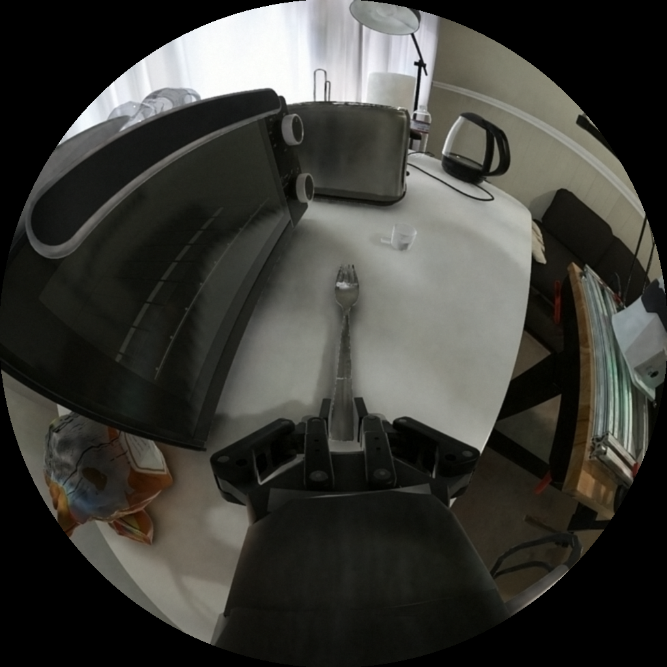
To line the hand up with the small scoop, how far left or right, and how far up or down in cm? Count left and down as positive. (-9.6, -19.4)
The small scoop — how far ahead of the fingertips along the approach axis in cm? 15.4
